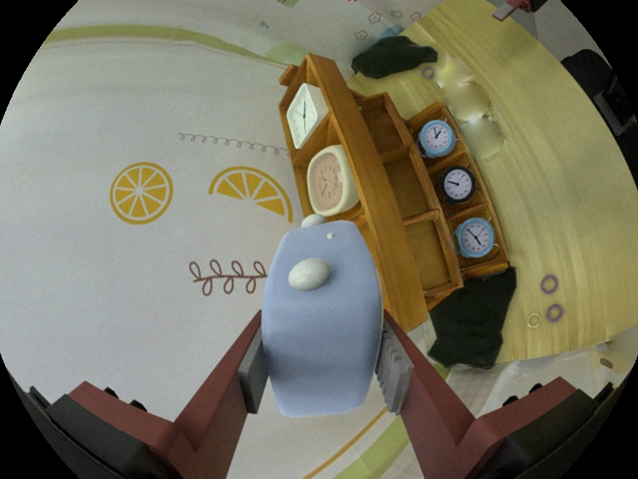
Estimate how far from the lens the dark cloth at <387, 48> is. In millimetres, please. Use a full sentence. The estimated depth of the dark cloth at <387, 48> from the camera is 498 mm.
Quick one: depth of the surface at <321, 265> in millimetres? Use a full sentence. The estimated depth of the surface at <321, 265> from the camera is 70 mm.
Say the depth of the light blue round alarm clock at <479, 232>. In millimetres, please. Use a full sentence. From the viewpoint of this photo, the light blue round alarm clock at <479, 232> is 428 mm away.
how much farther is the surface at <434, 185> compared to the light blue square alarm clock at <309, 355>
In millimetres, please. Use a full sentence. The surface at <434, 185> sits deeper in the scene than the light blue square alarm clock at <309, 355>, by 466 mm.
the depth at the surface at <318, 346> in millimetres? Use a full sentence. The distance between the lens and the surface at <318, 346> is 66 mm.
